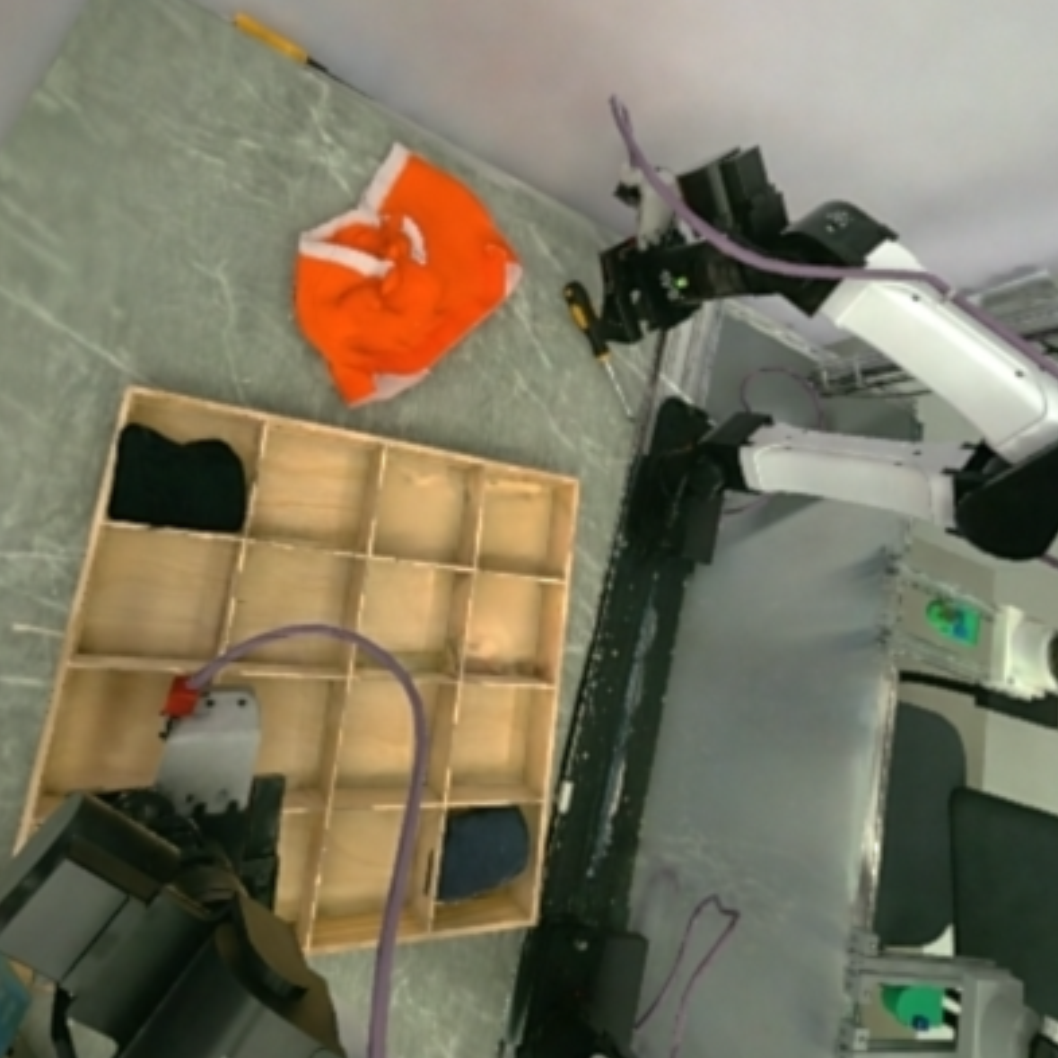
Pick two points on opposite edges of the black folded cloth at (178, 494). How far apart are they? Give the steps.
Physical size ≈ 7.6 cm
Edges: (174, 530), (185, 441)
Size in pixels = √((185 − 174)² + (530 − 441)²) = 90 px
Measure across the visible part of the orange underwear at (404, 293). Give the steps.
Physical size ≈ 17.4 cm
Edges: (333, 220), (453, 344)
Size in pixels = √((453 − 333)² + (344 − 220)²) = 173 px
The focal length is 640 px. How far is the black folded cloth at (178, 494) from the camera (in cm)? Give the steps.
Depth = focal length × physical size / size in pixels = 640 × 7.6 / 90 = 54.0 cm
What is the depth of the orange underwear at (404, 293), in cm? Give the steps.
Depth = focal length × physical size / size in pixels = 640 × 17.4 / 173 = 64.4 cm
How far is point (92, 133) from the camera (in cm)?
58.6
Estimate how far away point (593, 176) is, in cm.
78.7
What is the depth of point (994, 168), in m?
0.633
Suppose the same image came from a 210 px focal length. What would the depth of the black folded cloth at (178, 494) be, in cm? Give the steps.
Depth = focal length × physical size / size in pixels = 210 × 7.6 / 90 = 17.7 cm
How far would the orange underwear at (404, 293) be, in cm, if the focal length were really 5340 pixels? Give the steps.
Depth = focal length × physical size / size in pixels = 5340 × 17.4 / 173 = 537.1 cm
